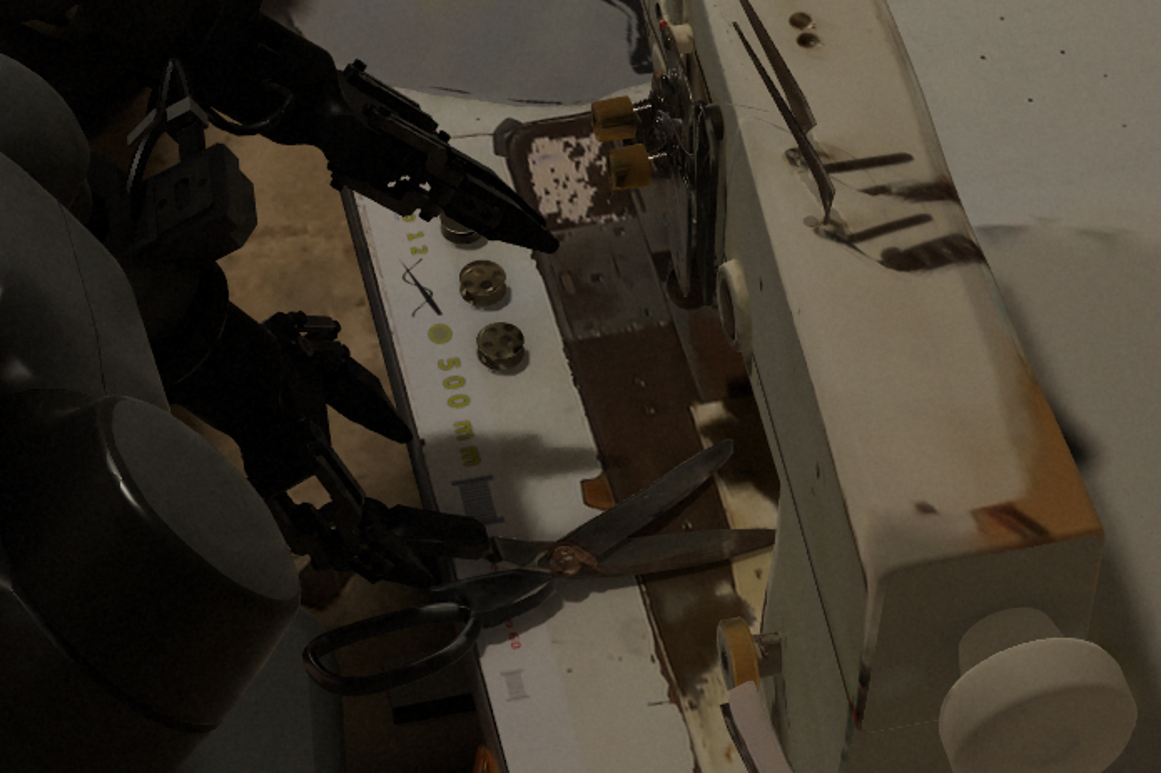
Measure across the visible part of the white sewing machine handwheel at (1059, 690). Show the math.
Real size ≈ 7.1 cm
Endpoints: (949, 690), (1129, 690)
Size in the image = 1129 − 949 = 180 px
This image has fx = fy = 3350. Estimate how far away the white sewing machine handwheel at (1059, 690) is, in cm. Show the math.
Distance = focal length × real size / size in the image = 3350 × 7.1 / 180 = 132.1 cm
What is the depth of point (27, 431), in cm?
108.6
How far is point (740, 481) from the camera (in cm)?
165.8
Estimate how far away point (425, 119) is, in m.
1.591
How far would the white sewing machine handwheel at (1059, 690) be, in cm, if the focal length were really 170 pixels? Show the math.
Distance = focal length × real size / size in the image = 170 × 7.1 / 180 = 6.7 cm
